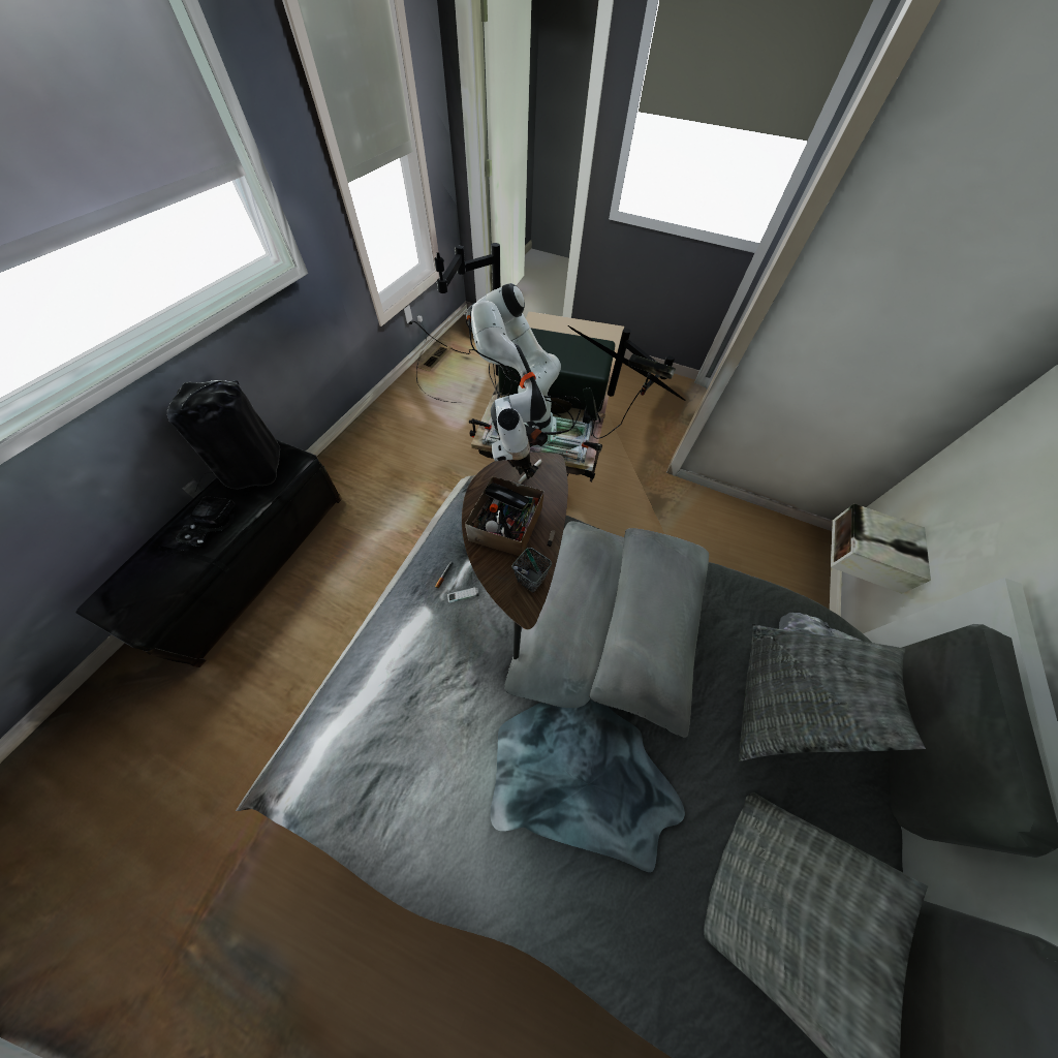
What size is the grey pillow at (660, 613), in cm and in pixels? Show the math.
Real span ≈ 72.6 cm
Endpoints: (638, 715), (677, 537)
Apparent span = √((677 − 638)² + (715 − 537)²) = 182 px
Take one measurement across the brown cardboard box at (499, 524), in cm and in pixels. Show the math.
Real span ≈ 25.3 cm
Endpoints: (492, 548), (514, 482)
Apparent span = √((514 − 492)² + (548 − 482)²) = 70 px
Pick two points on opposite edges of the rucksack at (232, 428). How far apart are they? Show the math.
Real span ≈ 33.6 cm
Endpoints: (200, 456), (255, 410)
Apparent span = √((255 − 200)² + (456 − 410)²) = 72 px
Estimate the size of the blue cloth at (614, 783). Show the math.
Real span ≈ 66.5 cm
Endpoints: (498, 751), (681, 802)
Apparent span = √((681 − 498)² + (802 − 751)²) = 190 px
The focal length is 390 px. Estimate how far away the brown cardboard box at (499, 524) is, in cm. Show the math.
Distance from the camera = focal length × real span ÷ apparent span = 390 × 25.3 ÷ 70 = 141.0 cm
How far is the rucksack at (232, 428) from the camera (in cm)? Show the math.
Distance from the camera = focal length × real span ÷ apparent span = 390 × 33.6 ÷ 72 = 182.0 cm
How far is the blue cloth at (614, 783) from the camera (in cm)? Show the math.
Distance from the camera = focal length × real span ÷ apparent span = 390 × 66.5 ÷ 190 = 136.5 cm
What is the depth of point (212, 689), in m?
1.96
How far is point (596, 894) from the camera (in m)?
1.23
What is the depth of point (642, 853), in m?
1.27
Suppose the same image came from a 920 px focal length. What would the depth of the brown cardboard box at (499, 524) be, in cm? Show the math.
Distance from the camera = focal length × real span ÷ apparent span = 920 × 25.3 ÷ 70 = 332.5 cm
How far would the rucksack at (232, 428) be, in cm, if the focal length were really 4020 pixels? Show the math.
Distance from the camera = focal length × real span ÷ apparent span = 4020 × 33.6 ÷ 72 = 1876.0 cm
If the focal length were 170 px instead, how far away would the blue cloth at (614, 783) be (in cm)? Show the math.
Distance from the camera = focal length × real span ÷ apparent span = 170 × 66.5 ÷ 190 = 59.5 cm
